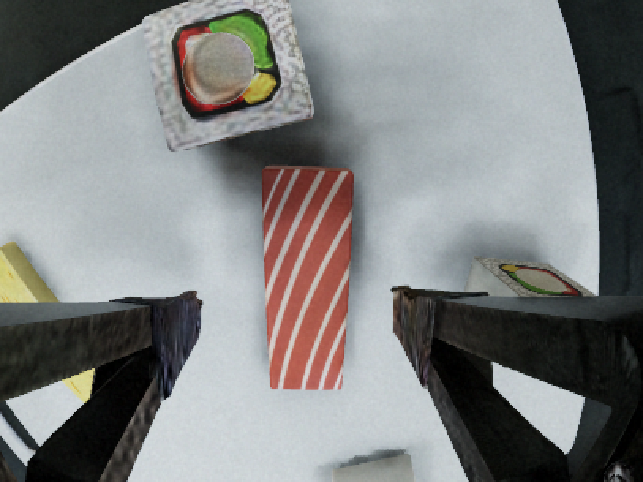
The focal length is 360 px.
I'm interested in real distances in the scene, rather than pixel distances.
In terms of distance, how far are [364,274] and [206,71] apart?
3.10 inches

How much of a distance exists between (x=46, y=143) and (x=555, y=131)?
0.184 meters

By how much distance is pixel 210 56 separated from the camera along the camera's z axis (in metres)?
0.075

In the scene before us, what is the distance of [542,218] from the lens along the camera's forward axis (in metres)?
0.116

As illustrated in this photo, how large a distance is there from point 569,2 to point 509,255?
0.104 meters

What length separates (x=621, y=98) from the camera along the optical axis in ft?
0.353

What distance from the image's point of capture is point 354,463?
15.0 cm

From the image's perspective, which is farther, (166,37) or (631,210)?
(631,210)

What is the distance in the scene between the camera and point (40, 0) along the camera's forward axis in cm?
8.7

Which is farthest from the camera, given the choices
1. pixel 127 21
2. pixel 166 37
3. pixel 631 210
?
pixel 631 210

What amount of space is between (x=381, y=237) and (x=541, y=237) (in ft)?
0.207

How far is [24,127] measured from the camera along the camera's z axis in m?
0.097

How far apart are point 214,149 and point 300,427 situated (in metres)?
0.116

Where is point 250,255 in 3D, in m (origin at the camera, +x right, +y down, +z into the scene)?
(-0.023, 0.005, 0.116)

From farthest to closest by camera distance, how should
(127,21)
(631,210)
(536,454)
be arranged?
(631,210) > (127,21) > (536,454)

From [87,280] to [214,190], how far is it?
0.210 ft

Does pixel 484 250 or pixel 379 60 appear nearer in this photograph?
pixel 379 60

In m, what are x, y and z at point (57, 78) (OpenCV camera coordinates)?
(-0.093, -0.056, 0.093)

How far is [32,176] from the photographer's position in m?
0.103

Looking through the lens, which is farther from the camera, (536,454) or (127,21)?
(127,21)

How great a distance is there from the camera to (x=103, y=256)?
114 millimetres

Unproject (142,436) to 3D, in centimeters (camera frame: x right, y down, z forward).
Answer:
(-3.8, 4.3, 6.3)

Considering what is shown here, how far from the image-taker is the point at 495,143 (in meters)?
0.107
